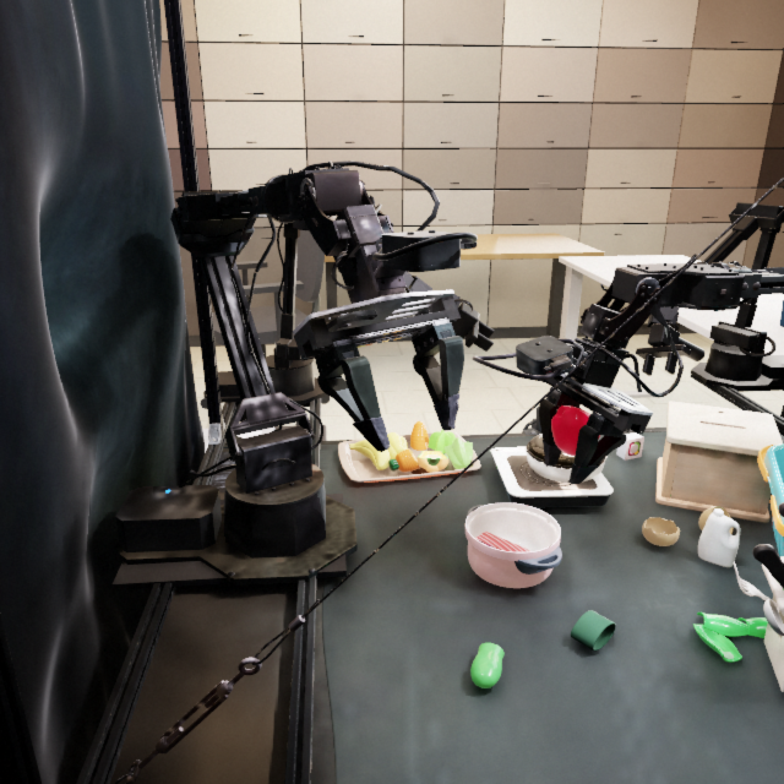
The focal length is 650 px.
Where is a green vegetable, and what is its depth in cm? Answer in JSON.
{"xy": [484, 667], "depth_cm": 63.3}
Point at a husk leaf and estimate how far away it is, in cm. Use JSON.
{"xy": [739, 627], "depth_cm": 70.4}
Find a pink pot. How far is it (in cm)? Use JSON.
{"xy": [534, 538], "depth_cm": 84.8}
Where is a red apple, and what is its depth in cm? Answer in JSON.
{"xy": [566, 440], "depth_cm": 74.3}
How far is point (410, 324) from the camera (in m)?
0.55
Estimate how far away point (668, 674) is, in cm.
65.4
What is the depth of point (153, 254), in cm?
86.8
